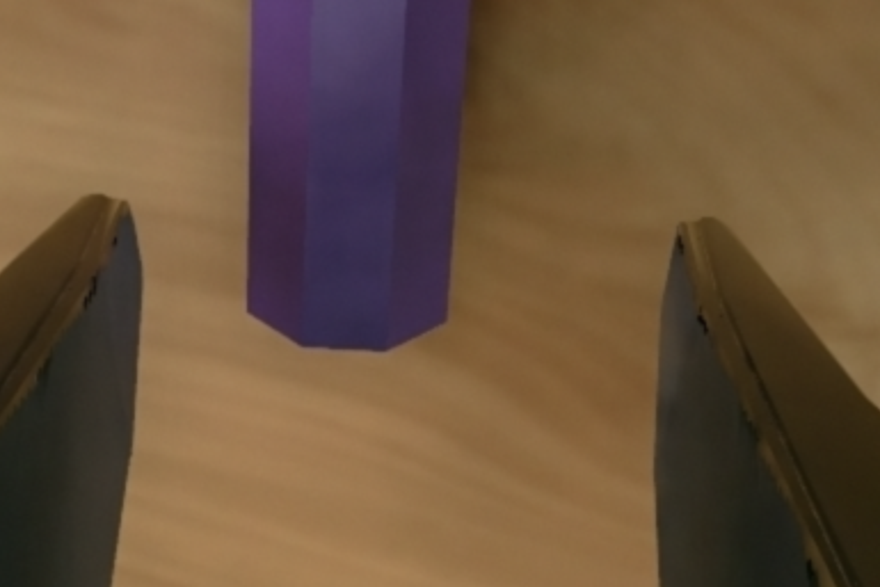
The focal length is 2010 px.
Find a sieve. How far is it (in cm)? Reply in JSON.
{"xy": [355, 126], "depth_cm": 14.7}
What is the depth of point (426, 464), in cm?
19.3
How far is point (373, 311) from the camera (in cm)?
15.5
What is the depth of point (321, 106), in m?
0.146
